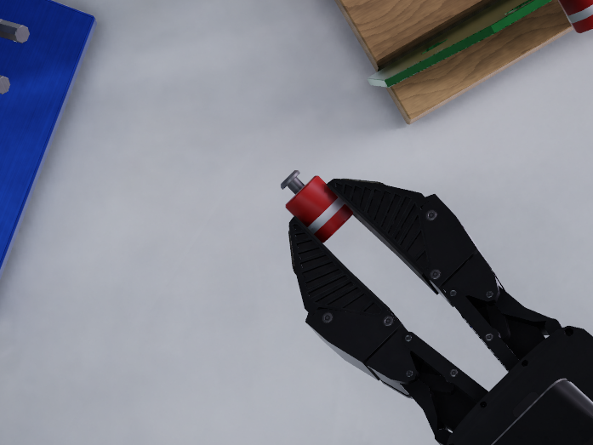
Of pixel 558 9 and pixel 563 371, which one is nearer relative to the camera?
pixel 563 371

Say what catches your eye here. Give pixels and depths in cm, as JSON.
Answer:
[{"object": "green plate", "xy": [487, 21], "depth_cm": 131.6}]

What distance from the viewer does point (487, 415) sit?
122.7 cm

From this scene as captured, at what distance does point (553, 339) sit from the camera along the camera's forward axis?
123.1 cm

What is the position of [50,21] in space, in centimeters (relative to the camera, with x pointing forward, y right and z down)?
(140.4, -11.6, -9.5)

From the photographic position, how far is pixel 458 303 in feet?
4.155

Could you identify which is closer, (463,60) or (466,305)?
(466,305)

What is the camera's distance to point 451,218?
4.211 feet

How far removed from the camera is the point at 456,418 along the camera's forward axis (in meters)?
1.259

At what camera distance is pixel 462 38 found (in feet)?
4.256

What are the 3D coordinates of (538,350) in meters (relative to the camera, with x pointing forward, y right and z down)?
(1.231, 0.101, 0.053)

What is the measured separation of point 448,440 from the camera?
48.37 inches

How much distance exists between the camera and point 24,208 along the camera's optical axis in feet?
4.601

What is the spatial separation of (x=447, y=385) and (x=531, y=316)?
0.046 meters

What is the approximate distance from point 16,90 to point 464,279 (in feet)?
0.846

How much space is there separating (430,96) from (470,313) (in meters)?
0.160

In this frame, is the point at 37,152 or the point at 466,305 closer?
the point at 466,305
